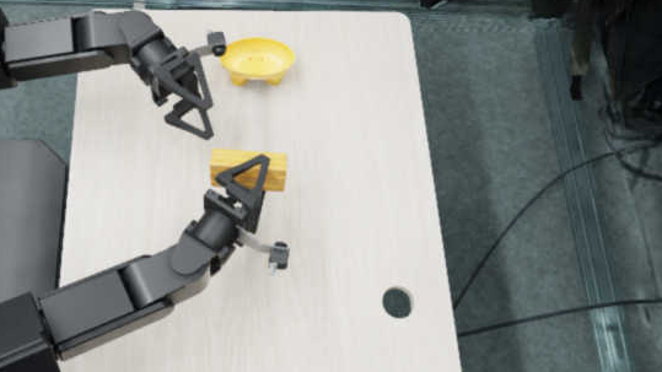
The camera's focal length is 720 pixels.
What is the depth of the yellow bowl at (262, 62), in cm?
121.6
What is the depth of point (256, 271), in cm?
111.9
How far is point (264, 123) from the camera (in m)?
1.233
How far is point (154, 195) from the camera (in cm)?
115.9
